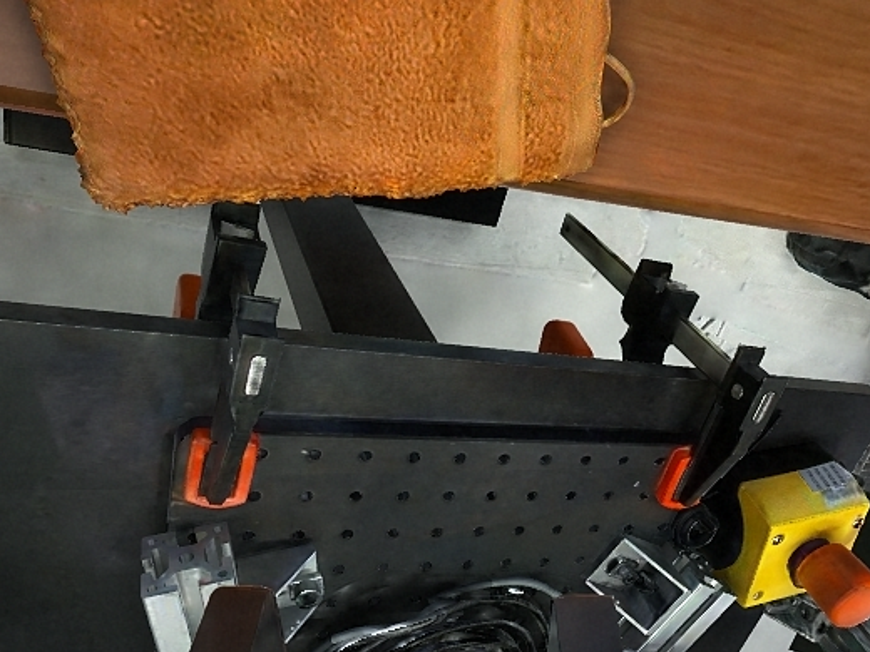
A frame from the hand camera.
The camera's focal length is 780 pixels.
The z-distance from the camera to the emergency stop button box @ (x=793, y=544) is 18.1 inches.
The fingertips would draw even with pixel (x=534, y=114) after a forward move of 8.4 inches.
Relative to the gripper, the emergency stop button box @ (x=793, y=544) is on the right.
The along-axis distance from the fingertips to pixel (x=720, y=580) works out to 10.7 inches.
I need to move sideways to line up with pixel (x=720, y=580), and the move is 6.8 inches right.
Measured against the claw, pixel (x=534, y=114) lies right.
